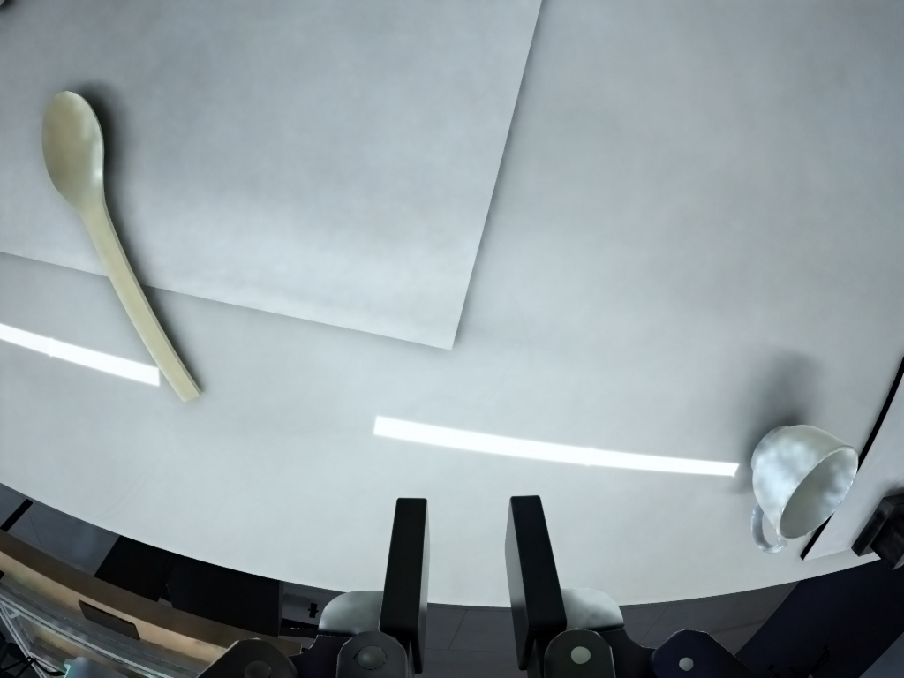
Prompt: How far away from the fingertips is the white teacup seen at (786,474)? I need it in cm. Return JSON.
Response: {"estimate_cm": 18}

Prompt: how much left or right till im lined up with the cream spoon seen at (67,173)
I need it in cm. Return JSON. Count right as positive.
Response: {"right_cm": -17}

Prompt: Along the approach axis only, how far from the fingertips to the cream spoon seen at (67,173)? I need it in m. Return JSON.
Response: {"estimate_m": 0.08}

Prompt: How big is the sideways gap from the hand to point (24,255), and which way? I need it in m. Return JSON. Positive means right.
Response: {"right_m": -0.21}

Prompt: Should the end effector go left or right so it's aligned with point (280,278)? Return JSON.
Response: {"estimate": "left"}

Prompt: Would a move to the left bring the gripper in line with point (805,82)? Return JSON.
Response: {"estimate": false}

